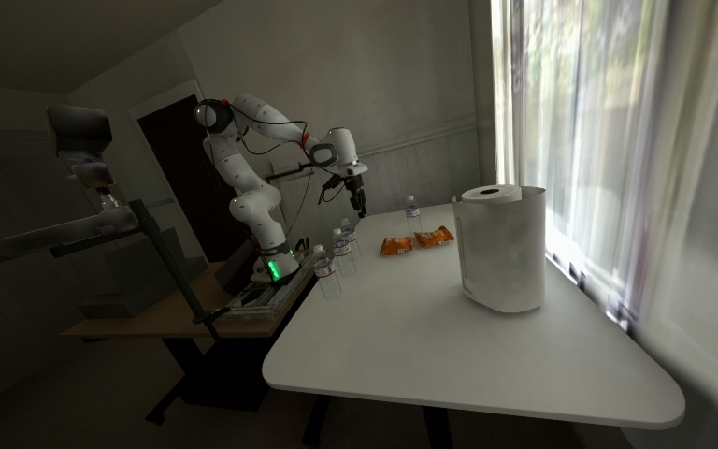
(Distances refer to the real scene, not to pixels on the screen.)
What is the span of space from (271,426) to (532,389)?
129.4 cm

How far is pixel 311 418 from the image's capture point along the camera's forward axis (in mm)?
1028

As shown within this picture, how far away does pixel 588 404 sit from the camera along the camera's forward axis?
0.346 metres

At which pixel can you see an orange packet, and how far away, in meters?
[398, 244], 0.944 meters

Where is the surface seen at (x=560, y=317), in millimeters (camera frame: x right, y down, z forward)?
(452, 209, 495)

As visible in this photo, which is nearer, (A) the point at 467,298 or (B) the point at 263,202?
(A) the point at 467,298

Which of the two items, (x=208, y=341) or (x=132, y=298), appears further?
(x=208, y=341)

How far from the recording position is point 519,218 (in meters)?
0.447

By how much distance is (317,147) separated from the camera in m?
0.810

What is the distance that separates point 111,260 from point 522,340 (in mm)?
1623

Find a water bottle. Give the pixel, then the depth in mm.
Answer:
(330,288), 724 mm

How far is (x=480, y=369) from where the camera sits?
43.2 cm

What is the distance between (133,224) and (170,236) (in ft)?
4.285

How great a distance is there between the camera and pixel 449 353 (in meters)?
0.479

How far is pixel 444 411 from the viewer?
609 millimetres

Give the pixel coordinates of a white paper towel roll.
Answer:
[511, 278]

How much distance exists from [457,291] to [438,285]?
59mm

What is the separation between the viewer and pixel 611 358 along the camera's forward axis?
39.7cm

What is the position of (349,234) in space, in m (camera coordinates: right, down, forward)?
(-0.041, 0.041, 0.929)

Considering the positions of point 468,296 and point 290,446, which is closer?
point 468,296
